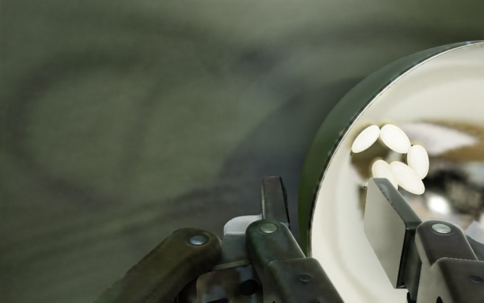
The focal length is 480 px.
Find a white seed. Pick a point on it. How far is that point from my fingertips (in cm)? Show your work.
Where the fingertips would meet: pixel (321, 201), depth ≈ 17.3 cm
White seed: pixel (364, 138), depth ≈ 21.9 cm
Forward = object depth - fingertip depth = 21.9 - 17.3 = 4.6 cm
Right of the fingertips ≈ 2.8 cm
Down from the fingertips ≈ -2.4 cm
Total distance = √(forward² + right² + down²) = √(4.6² + 2.8² + (-2.4)²) = 5.9 cm
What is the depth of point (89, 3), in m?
0.17
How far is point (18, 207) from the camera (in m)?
0.19
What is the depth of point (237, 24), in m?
0.19
